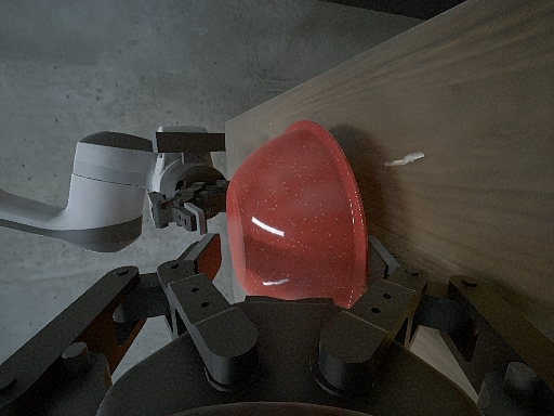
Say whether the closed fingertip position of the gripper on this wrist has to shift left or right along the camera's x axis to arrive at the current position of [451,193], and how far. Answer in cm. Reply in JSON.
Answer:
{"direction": "right", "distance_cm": 7.1}

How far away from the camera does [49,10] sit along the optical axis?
2.363 ft

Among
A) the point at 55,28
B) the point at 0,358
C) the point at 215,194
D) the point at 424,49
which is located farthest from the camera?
the point at 0,358

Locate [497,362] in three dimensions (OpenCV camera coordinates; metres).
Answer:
(0.062, 0.043, 0.069)

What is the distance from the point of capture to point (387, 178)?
0.149m

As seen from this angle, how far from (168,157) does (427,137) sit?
31.0cm

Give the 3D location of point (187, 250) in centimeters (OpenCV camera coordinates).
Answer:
(-4.7, 2.3, 13.1)

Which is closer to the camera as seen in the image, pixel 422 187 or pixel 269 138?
pixel 422 187

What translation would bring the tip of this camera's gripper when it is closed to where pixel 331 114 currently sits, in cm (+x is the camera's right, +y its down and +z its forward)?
(3.7, -10.1, 5.1)

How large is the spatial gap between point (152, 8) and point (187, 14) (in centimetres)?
10.7

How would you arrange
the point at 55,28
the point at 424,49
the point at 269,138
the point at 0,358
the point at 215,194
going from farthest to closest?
1. the point at 0,358
2. the point at 55,28
3. the point at 269,138
4. the point at 215,194
5. the point at 424,49

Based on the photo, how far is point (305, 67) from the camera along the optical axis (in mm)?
976

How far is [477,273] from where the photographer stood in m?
0.103

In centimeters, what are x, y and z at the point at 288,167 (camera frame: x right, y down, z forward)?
(0.7, -2.4, 14.5)

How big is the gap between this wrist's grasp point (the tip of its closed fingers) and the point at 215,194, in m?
0.149

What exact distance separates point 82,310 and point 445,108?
16.1 cm

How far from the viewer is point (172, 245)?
100.9 cm

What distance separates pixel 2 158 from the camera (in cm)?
77.9

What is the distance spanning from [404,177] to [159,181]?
0.995 ft

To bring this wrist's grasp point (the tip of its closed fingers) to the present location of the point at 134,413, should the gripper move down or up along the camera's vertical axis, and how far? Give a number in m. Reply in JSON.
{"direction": "down", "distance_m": 0.018}

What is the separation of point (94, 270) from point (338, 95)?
110.8 centimetres

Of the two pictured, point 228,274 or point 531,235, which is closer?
point 531,235

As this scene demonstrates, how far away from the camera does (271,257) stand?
0.140 m

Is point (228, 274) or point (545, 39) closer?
point (545, 39)

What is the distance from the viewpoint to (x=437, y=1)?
1.741 feet

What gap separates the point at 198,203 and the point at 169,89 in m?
0.771

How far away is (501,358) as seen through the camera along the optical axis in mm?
68
